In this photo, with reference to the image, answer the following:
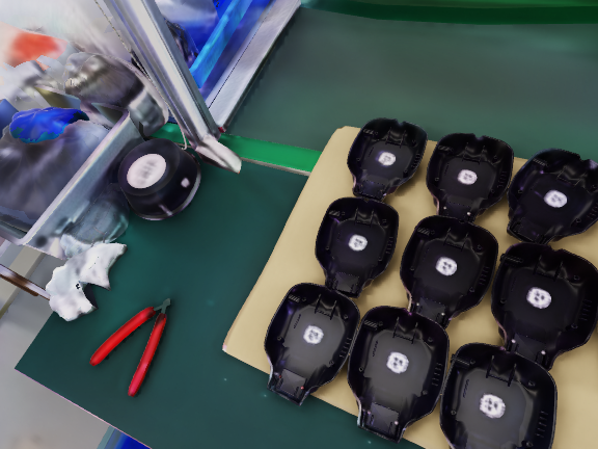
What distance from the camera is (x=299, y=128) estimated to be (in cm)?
64.8

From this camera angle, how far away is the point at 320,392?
0.424 m

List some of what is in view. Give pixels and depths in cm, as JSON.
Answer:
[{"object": "ear cup", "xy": [445, 265], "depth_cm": 45.2}, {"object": "blue plastic bag", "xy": [44, 126], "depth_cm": 59.6}, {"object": "metal post", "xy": [161, 60], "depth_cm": 48.2}]

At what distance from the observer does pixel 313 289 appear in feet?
1.496

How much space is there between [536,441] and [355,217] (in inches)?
11.22

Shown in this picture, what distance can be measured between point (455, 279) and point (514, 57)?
1.335ft

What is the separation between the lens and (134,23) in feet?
1.425

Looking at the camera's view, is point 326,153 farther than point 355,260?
Yes

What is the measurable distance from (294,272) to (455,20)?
0.531 meters

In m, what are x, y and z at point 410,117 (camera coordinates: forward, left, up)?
(0.611, -0.173, 0.165)

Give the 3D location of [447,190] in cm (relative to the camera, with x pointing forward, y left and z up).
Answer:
(49.5, -18.7, 4.2)

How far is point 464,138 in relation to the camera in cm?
50.7

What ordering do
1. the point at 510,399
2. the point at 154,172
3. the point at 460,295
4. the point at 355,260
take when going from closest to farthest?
the point at 510,399, the point at 460,295, the point at 355,260, the point at 154,172

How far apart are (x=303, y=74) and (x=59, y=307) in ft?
1.765

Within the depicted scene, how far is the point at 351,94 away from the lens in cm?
66.1

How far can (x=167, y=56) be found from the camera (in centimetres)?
49.5

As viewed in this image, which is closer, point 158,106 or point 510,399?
point 510,399

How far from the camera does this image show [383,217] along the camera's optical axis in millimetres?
488
